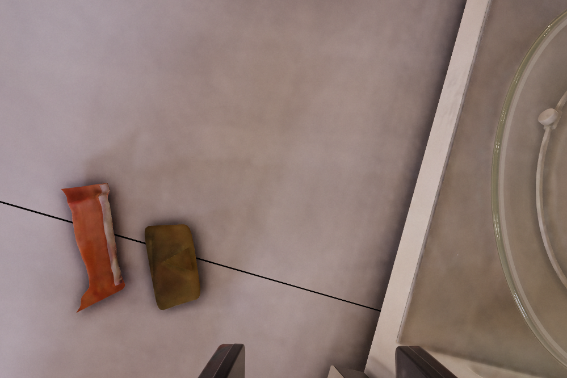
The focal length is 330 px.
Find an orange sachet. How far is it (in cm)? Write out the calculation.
Position in the image: (89, 225)
Edge pixels: (86, 186), (101, 300)
Size in the image = sqrt((101 - 86)^2 + (300 - 186)^2) = 115 px
Physical size ≈ 8.4 cm
Depth = focal length * physical size / size in the image = 330 * 8.4 / 115 = 24.1 cm
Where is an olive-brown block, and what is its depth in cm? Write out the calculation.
Position in the image: (179, 254)
Edge pixels: (166, 224), (179, 304)
Size in the image = sqrt((179 - 166)^2 + (304 - 224)^2) = 81 px
Physical size ≈ 6.4 cm
Depth = focal length * physical size / size in the image = 330 * 6.4 / 81 = 26.1 cm
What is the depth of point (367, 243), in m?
0.318
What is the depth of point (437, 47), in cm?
33.7
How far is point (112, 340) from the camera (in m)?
0.255
